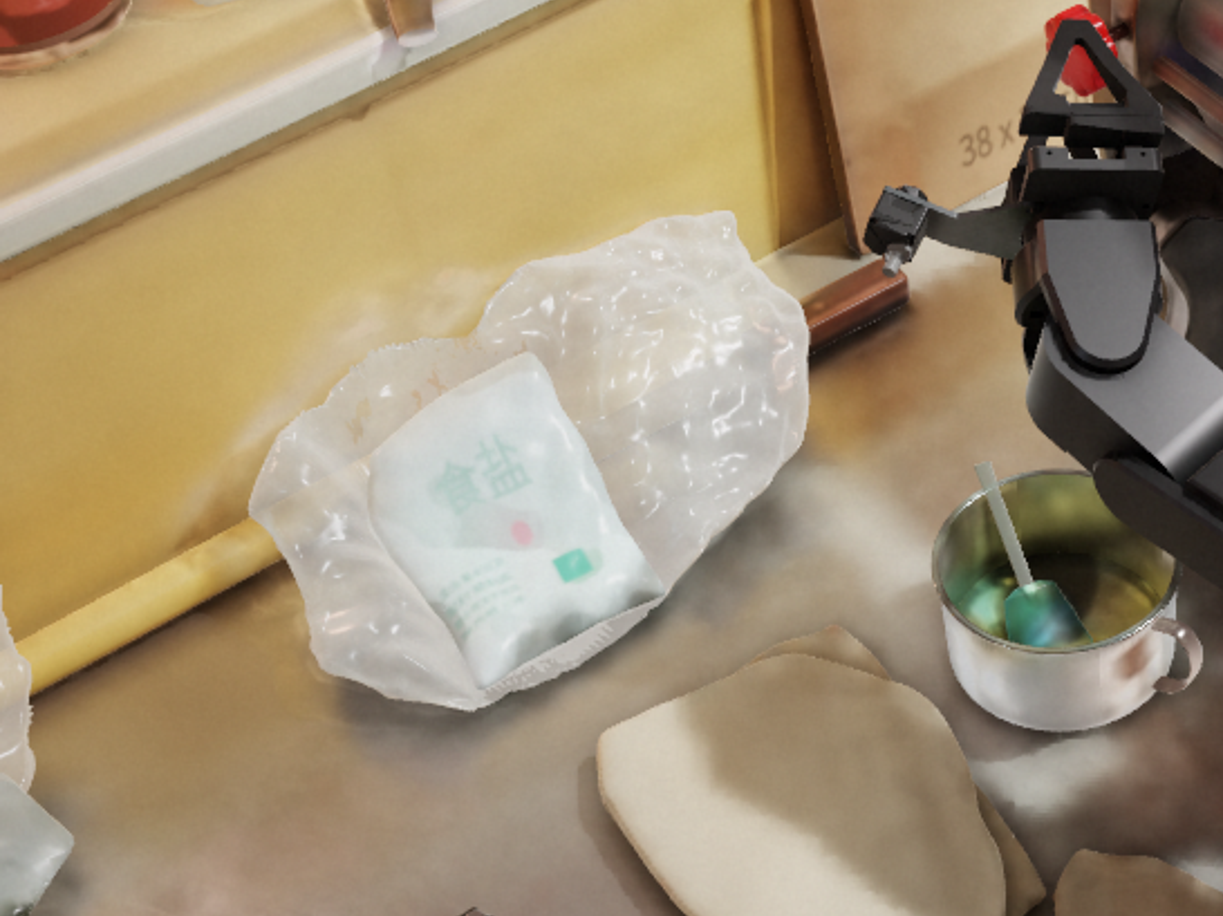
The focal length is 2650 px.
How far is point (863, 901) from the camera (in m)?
1.34
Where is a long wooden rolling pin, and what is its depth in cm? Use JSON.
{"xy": [157, 599], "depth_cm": 154.9}
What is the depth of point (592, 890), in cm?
139.1
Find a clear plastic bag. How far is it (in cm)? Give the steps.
Pixel: (704, 368)
Endpoints: (304, 603), (804, 322)
Size in pixels = √((804 − 304)² + (603 − 322)²) = 574 px
True size ≈ 33.6 cm
Depth = focal length × true size / size in pixels = 2650 × 33.6 / 574 = 155.1 cm
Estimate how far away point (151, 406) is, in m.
1.53
